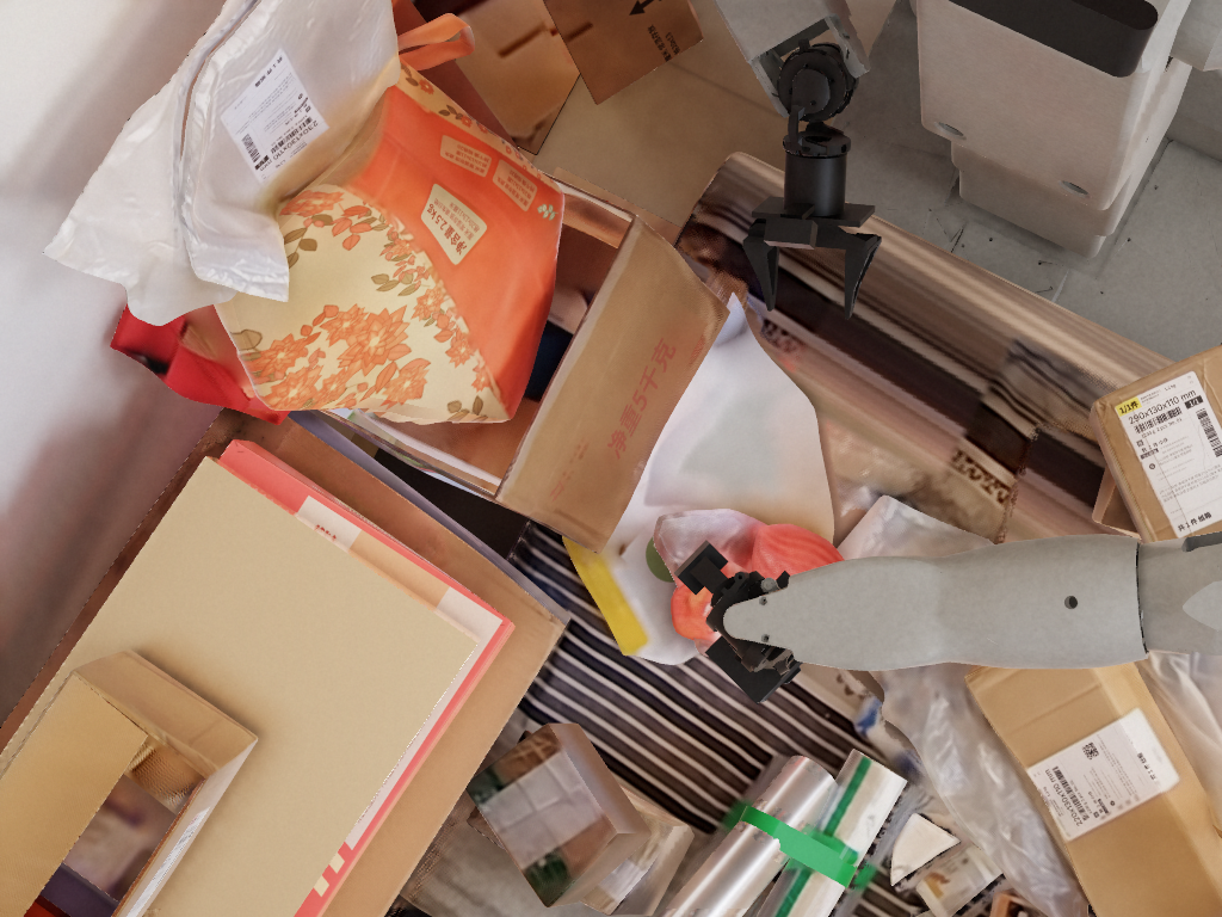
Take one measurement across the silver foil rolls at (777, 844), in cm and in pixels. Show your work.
Actual size ~ 12.6 cm
Edges: (741, 815), (840, 895)
Size in pixels = sqrt((840 - 741)**2 + (895 - 815)**2) = 127 px
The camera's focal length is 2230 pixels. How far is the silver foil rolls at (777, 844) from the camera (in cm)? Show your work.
Distance from the camera = focal length * actual size / size in pixels = 2230 * 12.6 / 127 = 221.2 cm
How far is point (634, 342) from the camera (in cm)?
204.9
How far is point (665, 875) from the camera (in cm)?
220.7
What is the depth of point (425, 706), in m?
1.878
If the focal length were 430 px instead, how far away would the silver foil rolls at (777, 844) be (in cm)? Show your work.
Distance from the camera = focal length * actual size / size in pixels = 430 * 12.6 / 127 = 42.7 cm
